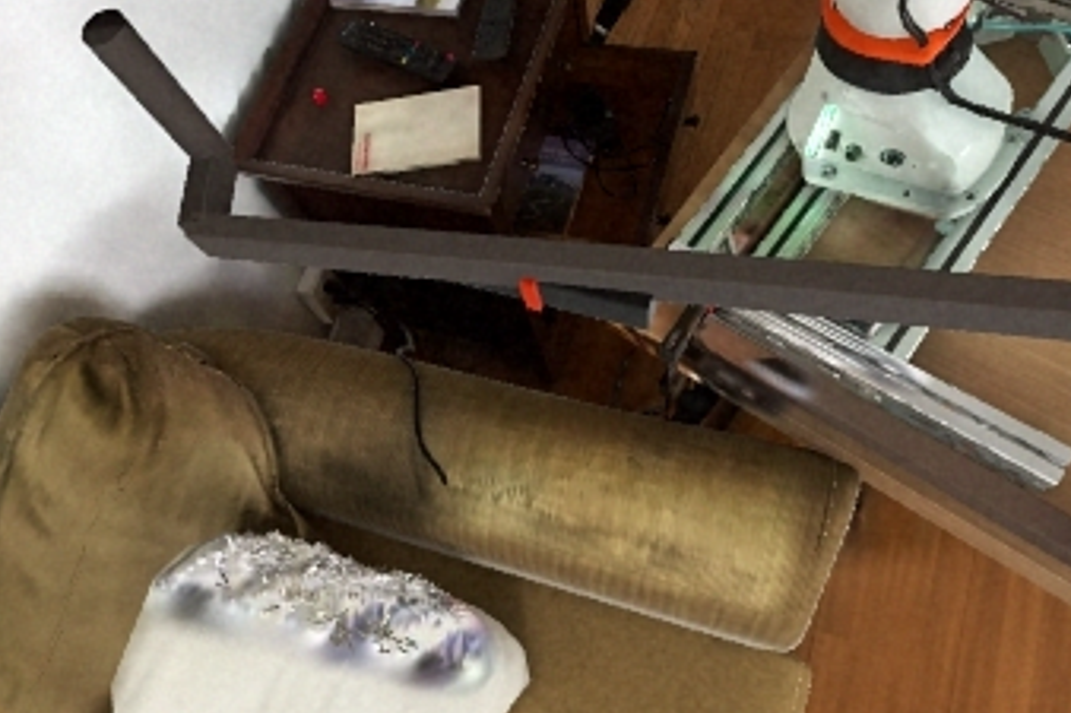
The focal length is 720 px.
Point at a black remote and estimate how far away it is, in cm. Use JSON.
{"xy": [381, 52], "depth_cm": 106.9}
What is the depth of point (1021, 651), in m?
1.234
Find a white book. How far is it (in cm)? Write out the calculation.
Location: (400, 137)
Opposite edges: (354, 141), (480, 122)
Size in pixels = sqrt((480 - 354)^2 + (141 - 122)^2) = 127 px
Physical size: about 18.6 cm
Depth = focal length * physical size / size in pixels = 720 * 18.6 / 127 = 105.4 cm
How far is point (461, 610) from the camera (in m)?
0.789
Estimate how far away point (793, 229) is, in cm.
76.0
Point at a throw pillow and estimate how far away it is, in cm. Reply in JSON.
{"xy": [327, 679], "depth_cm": 69.8}
